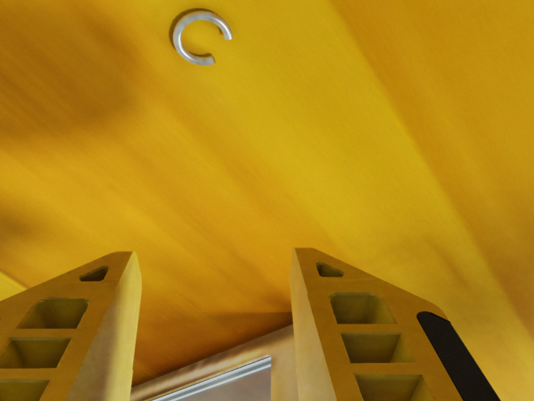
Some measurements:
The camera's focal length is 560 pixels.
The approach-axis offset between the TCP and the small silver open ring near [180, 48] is 7.8 centimetres.
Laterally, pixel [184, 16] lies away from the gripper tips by 1.2 centimetres left.
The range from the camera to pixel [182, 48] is 18.3 centimetres.
